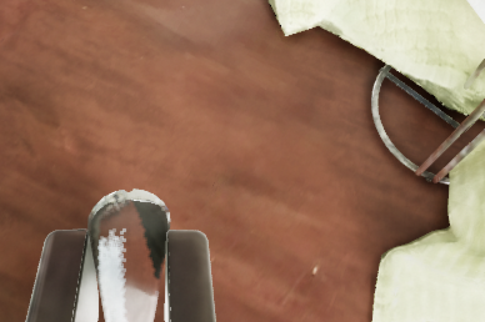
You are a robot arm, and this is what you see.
Q1. Please tell me the depth of the wire utensil seen at (430, 160) as seen from the camera.
Options: 17.8 centimeters | 40.6 centimeters | 26.9 centimeters
A1. 40.6 centimeters

Q2. left or right to line up w/ the wire utensil seen at (430, 160)?
Options: right | left
A2. right

